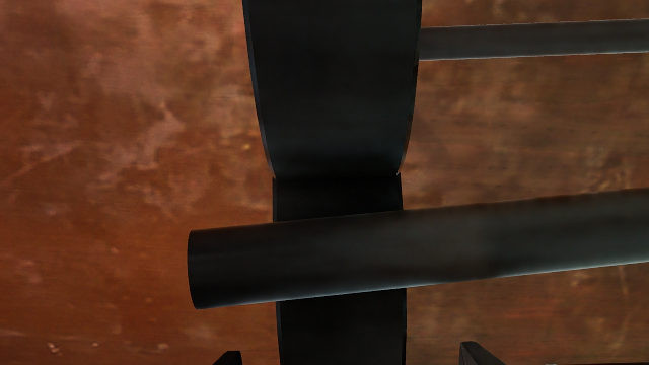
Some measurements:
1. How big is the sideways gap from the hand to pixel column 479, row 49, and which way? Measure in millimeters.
right: 42
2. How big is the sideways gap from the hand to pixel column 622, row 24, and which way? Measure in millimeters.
right: 84
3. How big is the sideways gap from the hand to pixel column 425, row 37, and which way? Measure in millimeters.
right: 25
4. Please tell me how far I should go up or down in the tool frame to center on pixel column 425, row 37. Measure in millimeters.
up: 56
